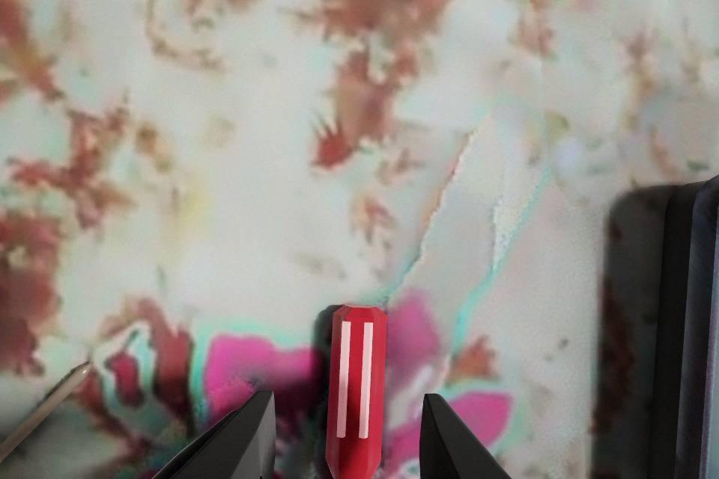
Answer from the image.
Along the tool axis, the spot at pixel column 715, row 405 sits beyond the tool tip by 1.3 centimeters.
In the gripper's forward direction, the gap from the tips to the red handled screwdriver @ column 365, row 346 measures 2.4 centimeters.
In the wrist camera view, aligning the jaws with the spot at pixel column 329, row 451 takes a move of 0.5 centimeters to the left and 2.6 centimeters down.
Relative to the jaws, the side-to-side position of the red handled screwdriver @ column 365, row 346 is 0.3 centimeters to the right.
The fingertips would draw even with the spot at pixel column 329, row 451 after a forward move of 1.7 centimeters.
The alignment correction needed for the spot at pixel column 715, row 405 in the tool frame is 7.9 centimeters to the right and 1.0 centimeters down.
